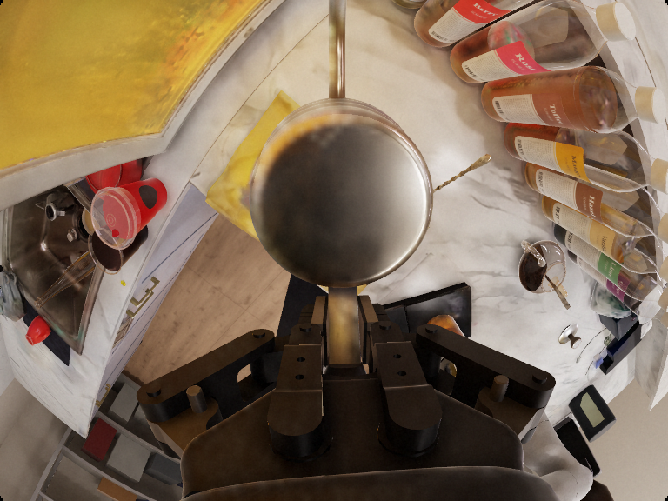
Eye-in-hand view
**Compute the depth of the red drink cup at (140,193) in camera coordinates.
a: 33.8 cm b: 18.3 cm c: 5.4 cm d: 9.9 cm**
a

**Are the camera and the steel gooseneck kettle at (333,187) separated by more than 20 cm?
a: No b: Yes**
a

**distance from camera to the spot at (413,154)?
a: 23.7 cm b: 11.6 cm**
b

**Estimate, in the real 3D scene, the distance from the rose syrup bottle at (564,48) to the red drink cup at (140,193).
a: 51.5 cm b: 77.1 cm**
a

